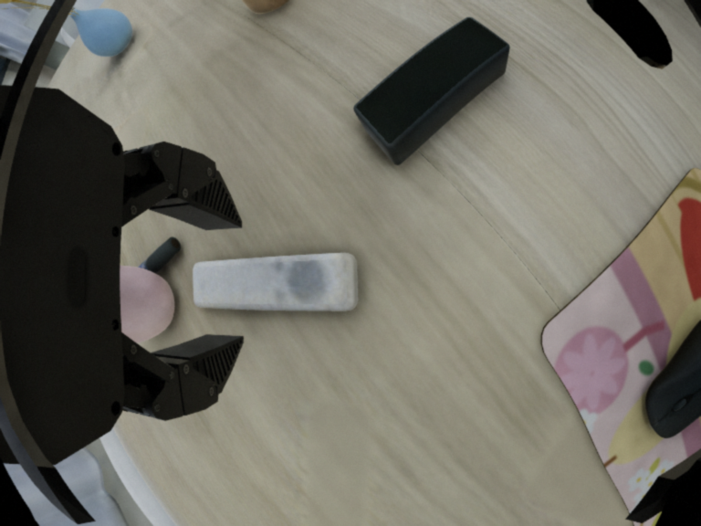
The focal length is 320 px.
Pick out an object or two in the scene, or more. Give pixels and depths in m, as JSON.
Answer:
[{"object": "blue vase", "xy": [108, 41], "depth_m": 0.320}, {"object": "white rectangular bar", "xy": [309, 292], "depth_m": 0.215}, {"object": "black rectangular block", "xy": [447, 91], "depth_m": 0.173}]

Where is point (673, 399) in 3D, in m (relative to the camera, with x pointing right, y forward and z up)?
(0.222, 0.124, -0.094)

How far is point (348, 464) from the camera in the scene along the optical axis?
0.701 ft

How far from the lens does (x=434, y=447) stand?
0.640ft

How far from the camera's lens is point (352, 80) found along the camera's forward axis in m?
0.229

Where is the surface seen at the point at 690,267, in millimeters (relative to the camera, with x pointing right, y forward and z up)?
(248, 137, -3)

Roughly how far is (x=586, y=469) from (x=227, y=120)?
42.5 centimetres

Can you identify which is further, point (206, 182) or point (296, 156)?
point (296, 156)

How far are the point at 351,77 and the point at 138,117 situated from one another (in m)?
0.295

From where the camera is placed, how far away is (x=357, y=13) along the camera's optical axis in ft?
0.763

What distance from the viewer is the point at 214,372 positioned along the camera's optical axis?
0.151 metres

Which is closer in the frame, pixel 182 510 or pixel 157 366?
pixel 157 366

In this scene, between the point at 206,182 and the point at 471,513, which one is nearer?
the point at 206,182

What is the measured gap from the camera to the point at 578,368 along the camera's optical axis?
16.5cm

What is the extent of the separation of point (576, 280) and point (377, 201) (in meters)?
0.147

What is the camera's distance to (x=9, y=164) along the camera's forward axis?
0.009m

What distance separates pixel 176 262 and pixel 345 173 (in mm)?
183

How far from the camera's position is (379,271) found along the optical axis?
21.5 cm
